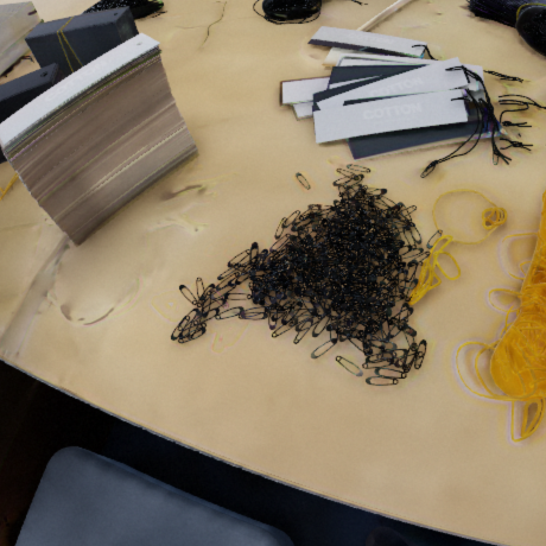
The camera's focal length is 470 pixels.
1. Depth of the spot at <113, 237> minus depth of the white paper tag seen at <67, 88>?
6.6 cm.
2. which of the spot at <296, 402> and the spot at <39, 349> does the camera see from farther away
The spot at <39, 349>.
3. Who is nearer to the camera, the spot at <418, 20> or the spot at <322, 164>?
The spot at <322, 164>.
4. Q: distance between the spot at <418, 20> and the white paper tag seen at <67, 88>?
39.0 cm.
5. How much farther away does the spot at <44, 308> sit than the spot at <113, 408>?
4.8 cm.
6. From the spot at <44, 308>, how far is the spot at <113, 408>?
10.6 cm.
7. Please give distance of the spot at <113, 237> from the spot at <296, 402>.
19.2 cm.
